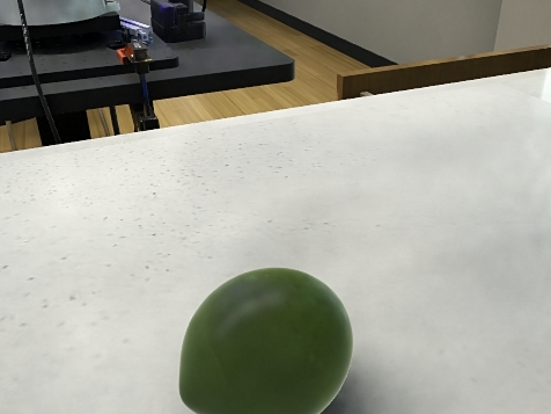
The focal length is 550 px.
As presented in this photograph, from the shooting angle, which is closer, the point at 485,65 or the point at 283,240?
the point at 283,240

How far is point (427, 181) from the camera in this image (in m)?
0.382

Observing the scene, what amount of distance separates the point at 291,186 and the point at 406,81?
0.472 meters

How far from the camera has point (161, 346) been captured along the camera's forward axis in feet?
0.821

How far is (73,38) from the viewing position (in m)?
0.793

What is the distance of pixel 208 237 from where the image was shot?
1.070 ft

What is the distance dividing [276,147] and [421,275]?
0.184 m

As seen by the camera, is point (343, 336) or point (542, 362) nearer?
point (343, 336)

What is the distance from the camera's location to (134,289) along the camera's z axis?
0.285m

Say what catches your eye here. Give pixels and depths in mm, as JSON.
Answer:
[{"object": "green lime", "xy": [272, 347], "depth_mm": 180}]

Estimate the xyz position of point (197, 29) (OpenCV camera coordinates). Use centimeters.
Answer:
(-11.9, -27.1, 82.6)

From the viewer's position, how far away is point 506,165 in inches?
15.81

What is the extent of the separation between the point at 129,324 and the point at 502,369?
0.170 m

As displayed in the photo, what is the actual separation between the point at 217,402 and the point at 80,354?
0.093 m

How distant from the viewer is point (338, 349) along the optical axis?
0.192 m

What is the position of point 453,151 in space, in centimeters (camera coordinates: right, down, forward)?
(13.9, -4.4, 42.4)

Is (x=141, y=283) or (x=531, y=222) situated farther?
(x=531, y=222)

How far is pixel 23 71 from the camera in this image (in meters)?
0.652
